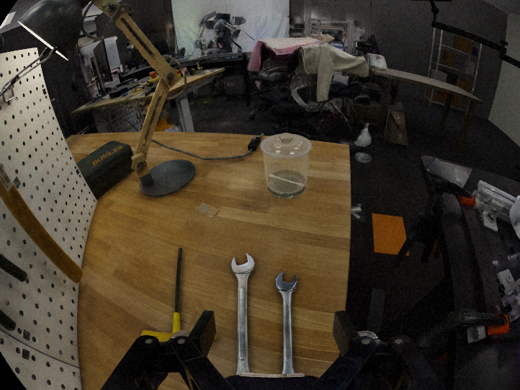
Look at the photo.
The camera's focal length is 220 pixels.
Prompt: What is the fingertip distance to the desk lamp at (176, 174)? Report lengths in cm.
Response: ~44.0 cm

Prompt: What is the fingertip distance to the small wrench at (283, 287)? Report lengths in cm.
Response: ~13.5 cm

Prompt: What is the fingertip distance to the clear container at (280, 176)? Report lengths in cm.
Response: ~27.1 cm

